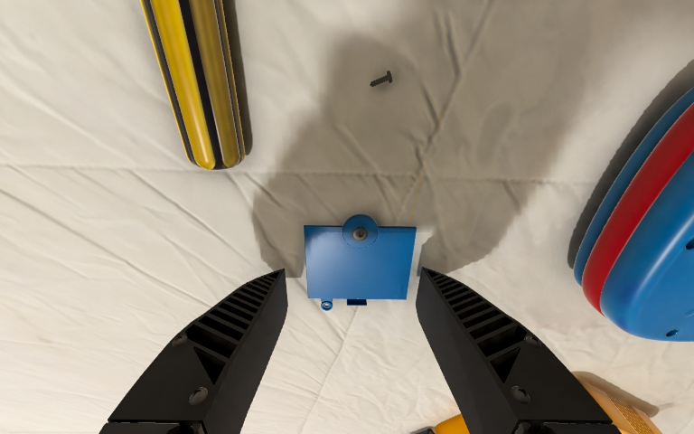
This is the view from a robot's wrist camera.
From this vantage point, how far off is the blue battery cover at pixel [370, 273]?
Maybe 12 centimeters.
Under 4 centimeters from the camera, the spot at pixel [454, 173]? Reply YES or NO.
NO
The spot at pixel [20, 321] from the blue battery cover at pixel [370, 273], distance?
The distance is about 24 centimeters.
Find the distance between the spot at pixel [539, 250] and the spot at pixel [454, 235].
Approximately 5 centimeters.
